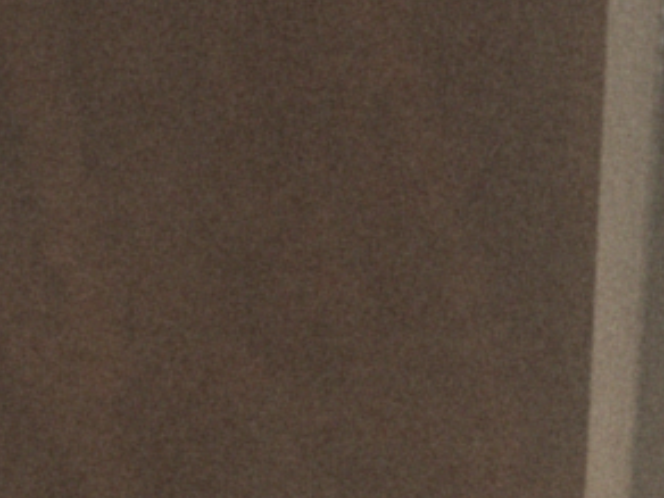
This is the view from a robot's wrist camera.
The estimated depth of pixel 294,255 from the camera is 17.2 cm.
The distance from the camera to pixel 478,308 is 24.8 cm.
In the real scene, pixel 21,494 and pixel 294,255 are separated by 5.4 cm, point to point.
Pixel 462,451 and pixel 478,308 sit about 2.4 cm from each other.
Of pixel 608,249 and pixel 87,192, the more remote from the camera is pixel 608,249.
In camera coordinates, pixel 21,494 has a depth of 12.5 cm.
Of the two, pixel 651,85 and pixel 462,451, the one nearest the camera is pixel 462,451.
